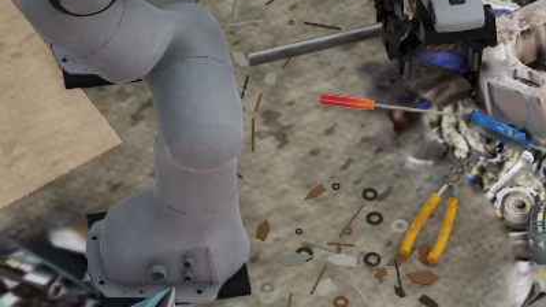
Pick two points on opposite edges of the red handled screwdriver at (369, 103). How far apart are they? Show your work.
Actual size ≈ 19.2 cm
Endpoints: (320, 98), (451, 114)
Size in pixels = √((451 − 320)² + (114 − 98)²) = 132 px
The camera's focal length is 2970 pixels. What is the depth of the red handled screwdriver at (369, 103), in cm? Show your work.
Depth = focal length × actual size ÷ size in pixels = 2970 × 19.2 ÷ 132 = 432.0 cm
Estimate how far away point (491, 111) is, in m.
4.30
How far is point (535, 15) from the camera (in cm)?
439.8
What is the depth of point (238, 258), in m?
4.07
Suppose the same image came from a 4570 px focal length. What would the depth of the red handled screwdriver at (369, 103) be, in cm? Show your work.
Depth = focal length × actual size ÷ size in pixels = 4570 × 19.2 ÷ 132 = 664.7 cm
